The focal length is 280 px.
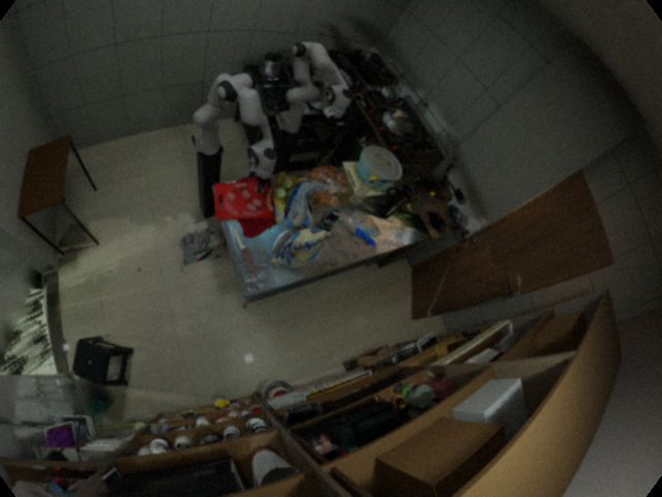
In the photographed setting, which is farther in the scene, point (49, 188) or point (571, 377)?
point (49, 188)

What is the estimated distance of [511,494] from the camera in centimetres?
33.5

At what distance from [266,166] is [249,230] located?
0.403 meters

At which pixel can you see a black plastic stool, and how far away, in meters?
(94, 354), 1.274 meters

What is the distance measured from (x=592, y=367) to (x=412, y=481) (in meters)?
0.782

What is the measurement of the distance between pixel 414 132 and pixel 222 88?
5.062ft

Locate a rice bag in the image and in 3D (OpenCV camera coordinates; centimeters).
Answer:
(305, 247), at (-12.4, -0.3, 135.4)

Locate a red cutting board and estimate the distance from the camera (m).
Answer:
(229, 207), 1.576 m

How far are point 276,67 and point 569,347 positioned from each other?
2982mm

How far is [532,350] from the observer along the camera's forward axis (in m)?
1.063

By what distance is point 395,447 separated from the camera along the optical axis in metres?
0.662

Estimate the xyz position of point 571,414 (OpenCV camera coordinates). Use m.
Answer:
(0.716, 0.494, 0.492)

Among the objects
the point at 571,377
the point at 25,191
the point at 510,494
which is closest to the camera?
the point at 510,494

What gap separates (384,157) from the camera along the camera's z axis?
202.3 cm

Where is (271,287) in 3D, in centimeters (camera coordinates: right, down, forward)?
(-33.4, 21.8, 151.8)

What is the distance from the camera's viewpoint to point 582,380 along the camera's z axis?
566 millimetres

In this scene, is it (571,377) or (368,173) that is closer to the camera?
(571,377)

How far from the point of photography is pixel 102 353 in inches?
51.35

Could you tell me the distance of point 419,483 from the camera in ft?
1.510

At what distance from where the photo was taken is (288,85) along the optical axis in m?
2.327
